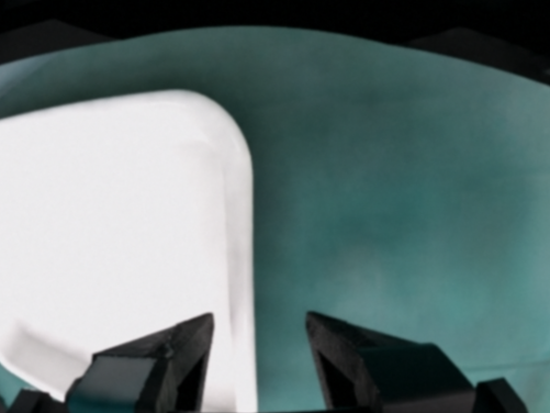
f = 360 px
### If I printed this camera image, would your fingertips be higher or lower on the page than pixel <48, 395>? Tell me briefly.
The fingertips are higher in the camera image.

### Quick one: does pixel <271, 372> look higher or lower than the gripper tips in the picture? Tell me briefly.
Pixel <271, 372> is lower in the picture.

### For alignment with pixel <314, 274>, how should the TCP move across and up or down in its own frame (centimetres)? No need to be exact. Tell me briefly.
Shift 3 cm right and 1 cm up.

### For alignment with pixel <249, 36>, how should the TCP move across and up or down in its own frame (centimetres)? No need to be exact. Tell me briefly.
Shift 0 cm left and 13 cm up.

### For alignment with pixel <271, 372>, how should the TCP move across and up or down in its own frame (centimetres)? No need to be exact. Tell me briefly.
Shift 1 cm right and 6 cm down.

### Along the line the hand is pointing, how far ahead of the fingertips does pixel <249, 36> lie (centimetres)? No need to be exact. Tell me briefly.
Something like 4 cm.

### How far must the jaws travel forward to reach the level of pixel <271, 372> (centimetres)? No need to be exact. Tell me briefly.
It's 3 cm.

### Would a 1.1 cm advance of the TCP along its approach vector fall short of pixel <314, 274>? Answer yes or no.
Yes

